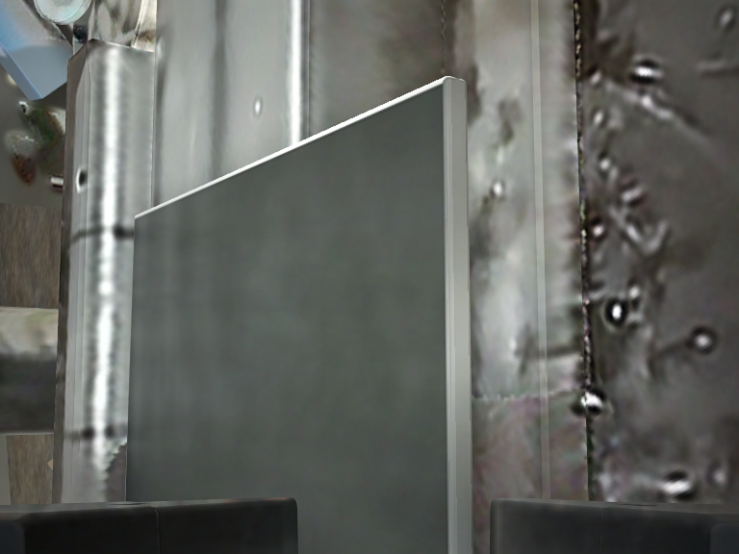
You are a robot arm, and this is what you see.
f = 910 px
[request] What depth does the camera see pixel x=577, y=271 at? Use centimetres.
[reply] Depth: 17.4cm.
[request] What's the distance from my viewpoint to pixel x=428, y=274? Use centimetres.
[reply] About 13.0cm.
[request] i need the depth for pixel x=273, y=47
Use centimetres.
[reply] Approximately 18.7cm.
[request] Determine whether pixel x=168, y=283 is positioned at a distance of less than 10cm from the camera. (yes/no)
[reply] No
